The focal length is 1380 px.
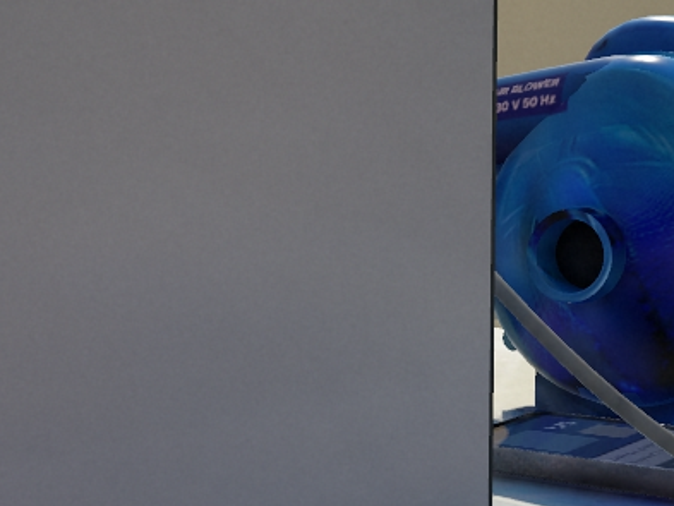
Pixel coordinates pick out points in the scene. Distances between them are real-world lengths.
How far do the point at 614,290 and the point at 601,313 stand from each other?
13mm

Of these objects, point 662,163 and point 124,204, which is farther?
point 662,163

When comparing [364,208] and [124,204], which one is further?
[364,208]

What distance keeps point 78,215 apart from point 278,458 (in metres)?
0.087

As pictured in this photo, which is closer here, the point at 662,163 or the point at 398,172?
the point at 398,172

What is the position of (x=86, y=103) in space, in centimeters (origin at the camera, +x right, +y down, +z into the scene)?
(-5.4, -3.3, 29.8)

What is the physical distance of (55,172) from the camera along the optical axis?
0.293 metres

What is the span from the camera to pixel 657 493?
0.481 metres

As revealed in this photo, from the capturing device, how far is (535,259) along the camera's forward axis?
0.601m

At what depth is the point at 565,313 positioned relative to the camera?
605 millimetres

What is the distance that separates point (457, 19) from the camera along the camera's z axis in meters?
0.386

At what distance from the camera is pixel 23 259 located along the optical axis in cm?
28.8

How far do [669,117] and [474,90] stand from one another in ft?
0.706

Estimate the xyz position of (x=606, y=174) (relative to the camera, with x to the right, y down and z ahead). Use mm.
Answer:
(112, -33, 592)

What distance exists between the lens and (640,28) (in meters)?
0.690

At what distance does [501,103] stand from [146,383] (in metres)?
0.366

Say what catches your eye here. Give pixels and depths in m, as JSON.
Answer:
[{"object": "power cord", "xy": [601, 390], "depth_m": 0.444}]

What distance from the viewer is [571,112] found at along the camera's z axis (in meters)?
0.616
